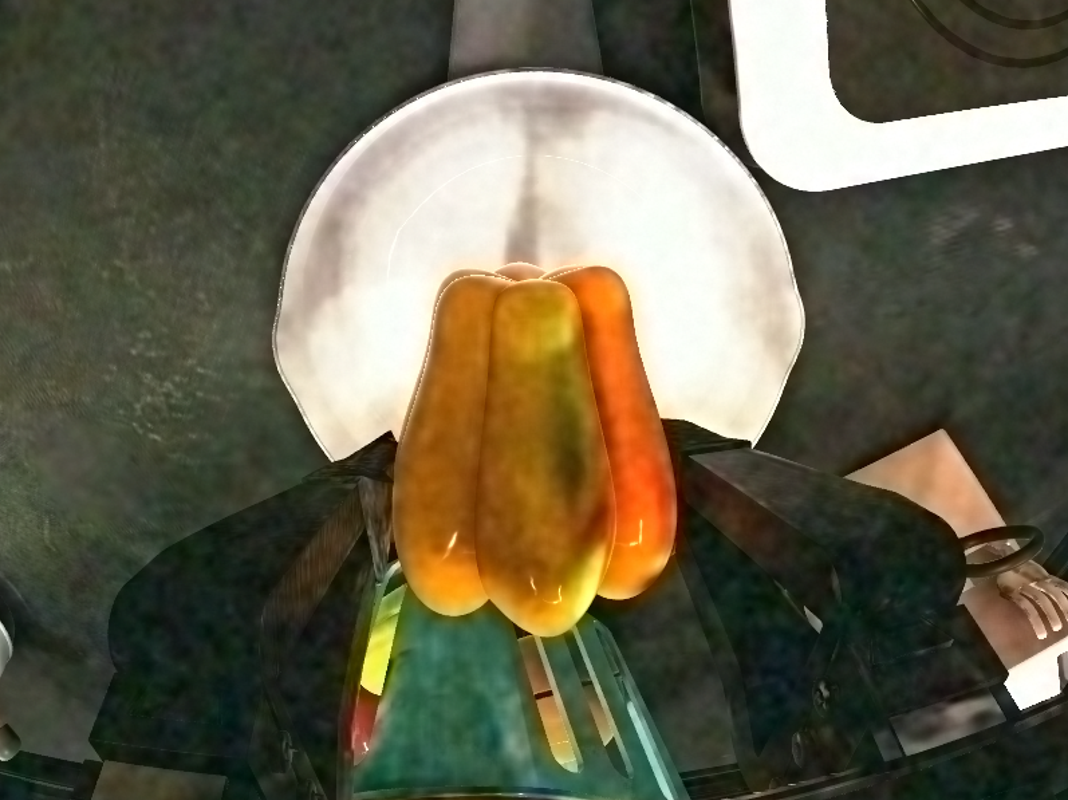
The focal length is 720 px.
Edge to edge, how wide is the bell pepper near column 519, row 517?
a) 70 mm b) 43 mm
b) 43 mm
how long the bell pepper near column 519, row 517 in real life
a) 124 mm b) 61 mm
b) 61 mm
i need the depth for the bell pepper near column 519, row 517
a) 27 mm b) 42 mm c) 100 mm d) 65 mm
c) 100 mm
